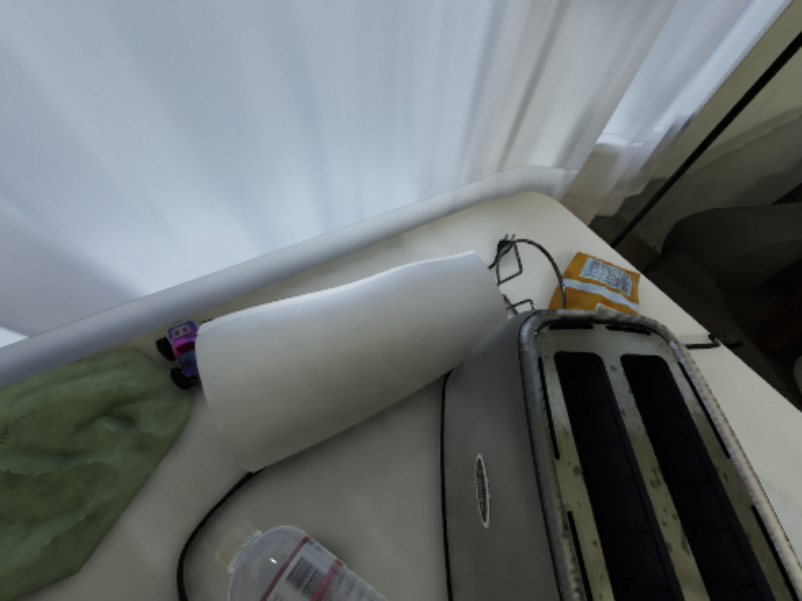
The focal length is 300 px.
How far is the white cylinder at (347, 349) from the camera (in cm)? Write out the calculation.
Real span ≈ 27.0 cm
Endpoints: (208, 405), (498, 289)
Span in the image = √((498 - 208)² + (405 - 289)²) = 312 px
Depth = focal length · real span / span in the image = 300 · 27.0 / 312 = 26.0 cm
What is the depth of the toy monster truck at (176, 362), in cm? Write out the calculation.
Real span ≈ 6.1 cm
Endpoints: (176, 384), (177, 324)
Span in the image = √((177 - 176)² + (384 - 324)²) = 60 px
Depth = focal length · real span / span in the image = 300 · 6.1 / 60 = 30.5 cm
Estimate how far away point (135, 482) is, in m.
0.269
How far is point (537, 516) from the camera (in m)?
0.154
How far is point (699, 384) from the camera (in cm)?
20.3
